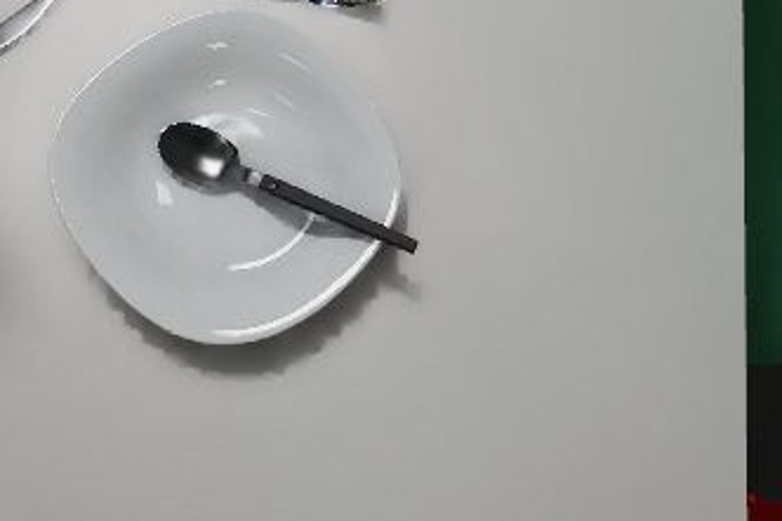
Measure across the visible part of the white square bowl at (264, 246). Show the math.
True span ≈ 20.9 cm
Edges: (113, 287), (336, 63)
Span in pixels = √((336 - 113)² + (287 - 63)²) = 316 px
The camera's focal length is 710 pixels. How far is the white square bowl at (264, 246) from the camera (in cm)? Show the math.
Depth = focal length × true span / span in pixels = 710 × 20.9 / 316 = 47.0 cm
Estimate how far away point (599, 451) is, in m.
0.51
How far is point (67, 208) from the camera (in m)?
0.45
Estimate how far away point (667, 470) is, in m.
0.51
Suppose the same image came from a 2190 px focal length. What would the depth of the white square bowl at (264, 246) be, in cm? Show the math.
Depth = focal length × true span / span in pixels = 2190 × 20.9 / 316 = 144.8 cm
